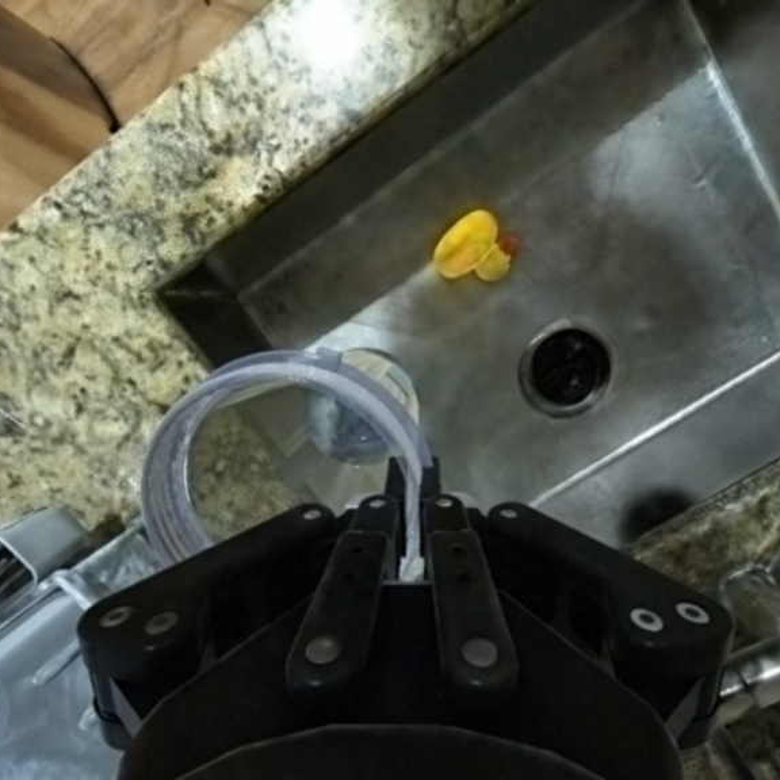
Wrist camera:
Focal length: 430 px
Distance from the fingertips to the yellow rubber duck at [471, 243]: 28.7 centimetres.
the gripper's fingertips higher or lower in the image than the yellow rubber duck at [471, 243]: Lower.
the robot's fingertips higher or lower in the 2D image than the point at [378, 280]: Lower.
